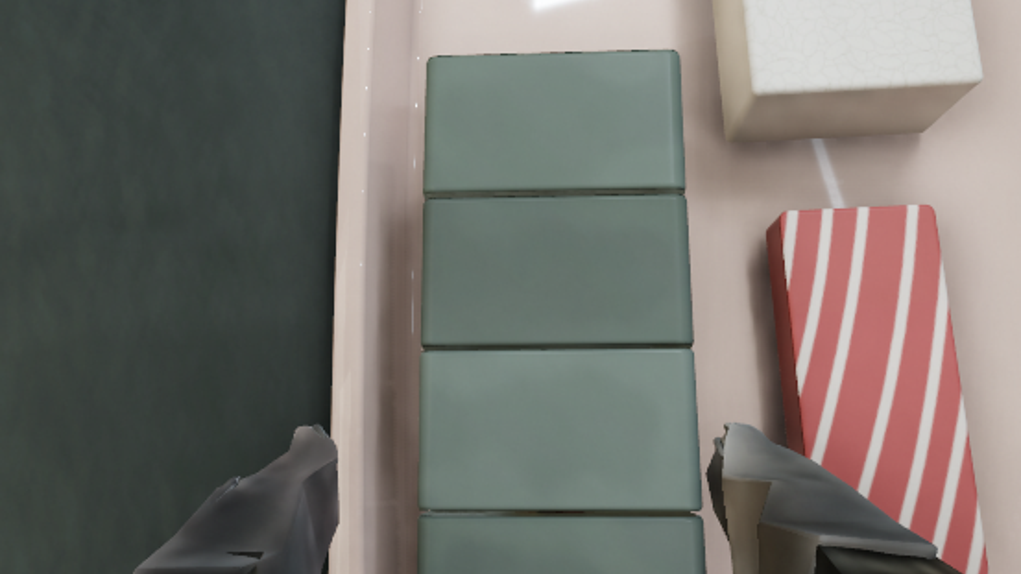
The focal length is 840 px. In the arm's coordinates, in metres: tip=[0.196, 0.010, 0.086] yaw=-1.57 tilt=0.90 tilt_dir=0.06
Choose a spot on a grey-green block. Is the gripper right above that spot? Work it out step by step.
Grey-green block: at (637, 242)
Where the gripper would land: (524, 437)
Gap right in the image ≈ 0.016 m
Gap up in the image ≈ 0.025 m
Image right, in the arm's axes = (cos(yaw), sin(yaw)) = (cos(-1.57), sin(-1.57)) = (0.001, -1.000)
Image up, in the arm's axes = (-sin(yaw), cos(yaw)) = (1.000, 0.001)
Move = gap right × image right + gap up × image up = 0.016 × (0.001, -1.000) + 0.025 × (1.000, 0.001) = (0.025, -0.016) m
New position = tip + move = (0.196, 0.010) + (0.025, -0.016) = (0.221, -0.006) m
Length of the move = √(0.025² + (-0.016)²) = 0.030 m
Lined up (within 0.02 m)? 0.030 ≥ 0.02, so no
